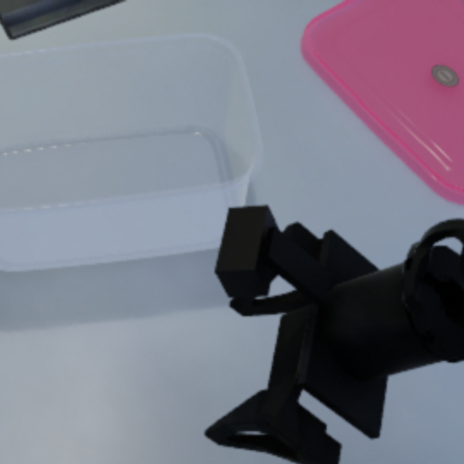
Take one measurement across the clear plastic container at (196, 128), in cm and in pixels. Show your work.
Actual size ≈ 17.8 cm
Edges: (92, 43), (116, 260)
Size in the image = √((116 − 92)² + (260 − 43)²) = 218 px
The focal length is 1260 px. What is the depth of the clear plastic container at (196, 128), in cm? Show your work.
Depth = focal length × actual size / size in the image = 1260 × 17.8 / 218 = 102.9 cm
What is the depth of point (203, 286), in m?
1.009
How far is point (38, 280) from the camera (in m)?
1.018
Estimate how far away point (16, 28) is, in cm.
116.4
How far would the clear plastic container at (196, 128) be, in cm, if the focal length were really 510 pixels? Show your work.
Depth = focal length × actual size / size in the image = 510 × 17.8 / 218 = 41.6 cm
